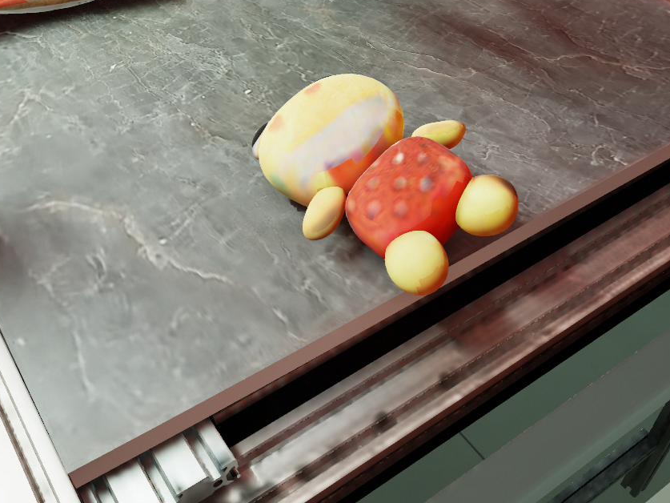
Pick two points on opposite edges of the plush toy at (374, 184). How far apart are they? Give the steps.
Actual size ~ 12.8 cm
Edges: (311, 240), (447, 121)
Apparent size = sqrt((447 - 311)**2 + (240 - 121)**2) = 181 px
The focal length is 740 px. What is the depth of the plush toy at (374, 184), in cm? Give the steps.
Distance from the camera = focal length * actual size / apparent size = 740 * 12.8 / 181 = 52.3 cm
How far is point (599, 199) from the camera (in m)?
0.631
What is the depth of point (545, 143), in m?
0.617
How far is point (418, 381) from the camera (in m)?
0.513
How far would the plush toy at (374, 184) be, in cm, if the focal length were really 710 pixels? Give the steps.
Distance from the camera = focal length * actual size / apparent size = 710 * 12.8 / 181 = 50.2 cm
